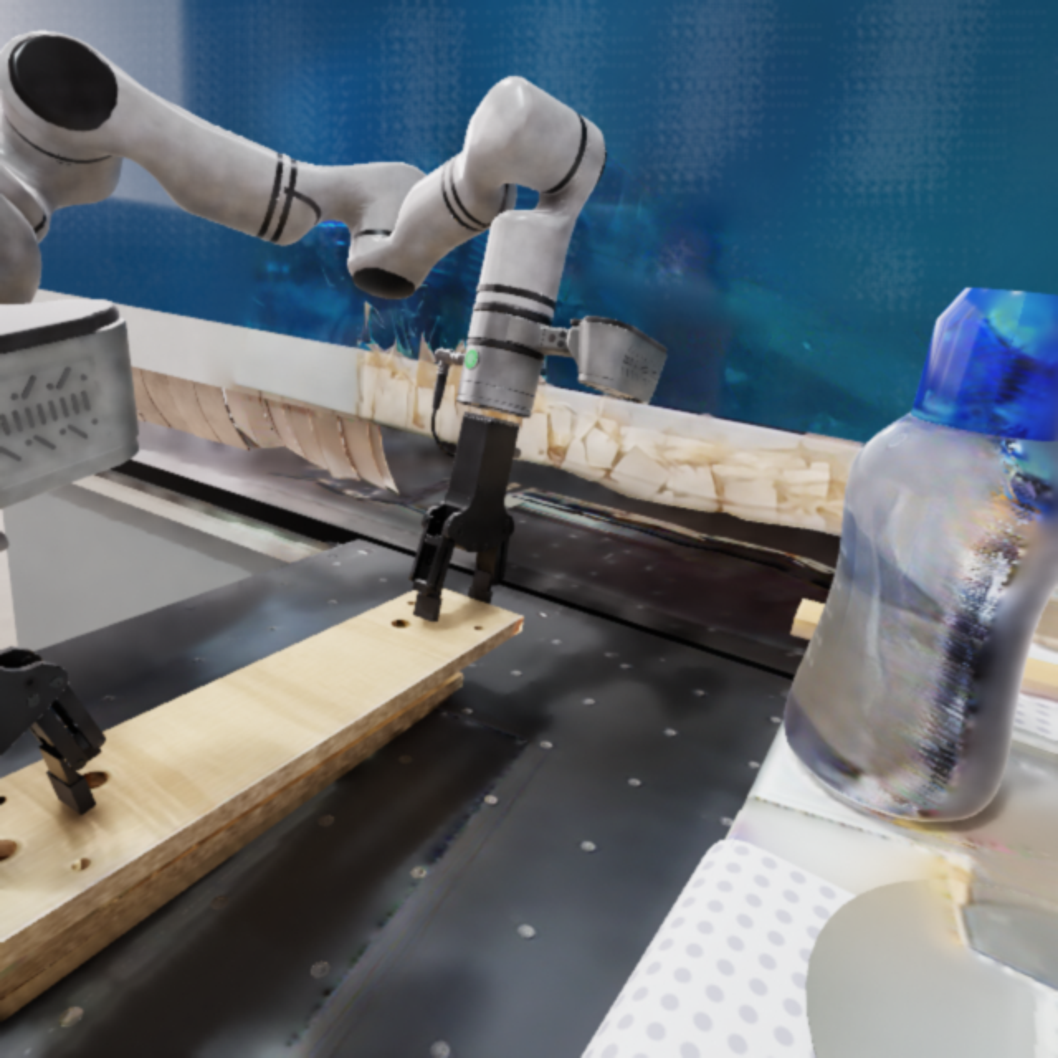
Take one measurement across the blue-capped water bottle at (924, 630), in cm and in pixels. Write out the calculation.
Actual size ≈ 18.8 cm
Opposite edges: (875, 809), (979, 433)
Size in the image = √((979 - 875)² + (809 - 433)²) = 390 px
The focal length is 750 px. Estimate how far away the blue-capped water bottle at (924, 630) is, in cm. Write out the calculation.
Distance = focal length × actual size / size in the image = 750 × 18.8 / 390 = 36.2 cm
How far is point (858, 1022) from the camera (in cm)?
26.5
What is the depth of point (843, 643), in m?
0.383
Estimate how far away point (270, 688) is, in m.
0.439
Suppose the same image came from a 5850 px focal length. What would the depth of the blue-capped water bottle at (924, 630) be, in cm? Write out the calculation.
Distance = focal length × actual size / size in the image = 5850 × 18.8 / 390 = 282.0 cm
